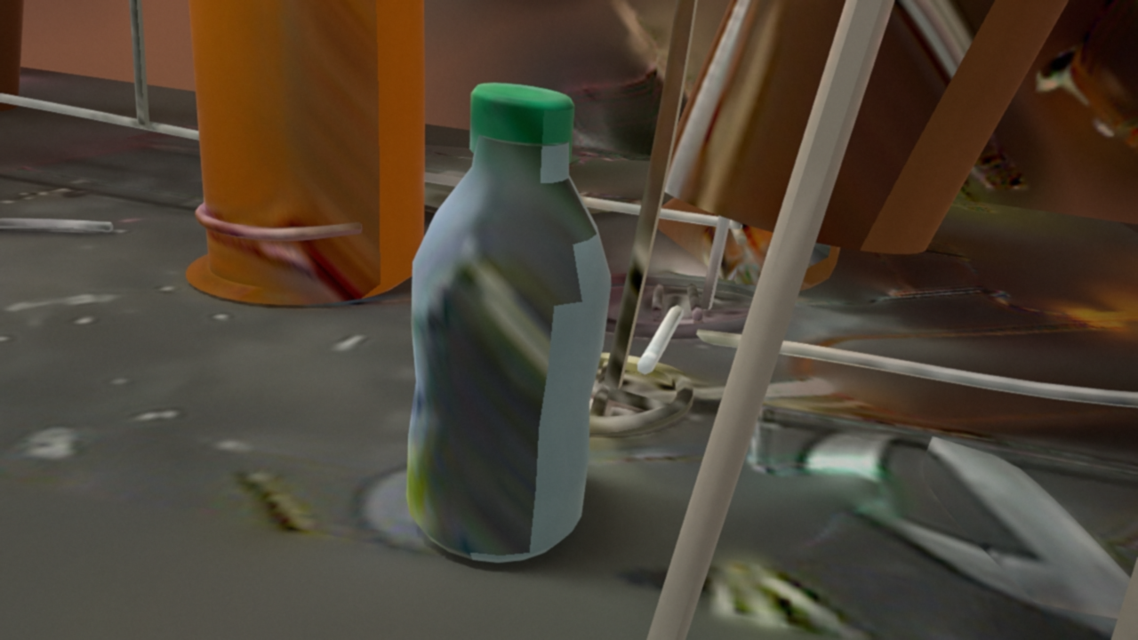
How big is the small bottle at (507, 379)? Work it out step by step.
Actual span ≈ 12.7 cm
Edges: (500, 562), (517, 142)
Apparent span = √((517 - 500)² + (562 - 142)²) = 420 px
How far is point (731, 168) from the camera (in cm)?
32.1
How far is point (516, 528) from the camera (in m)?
0.26
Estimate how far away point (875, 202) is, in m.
0.33
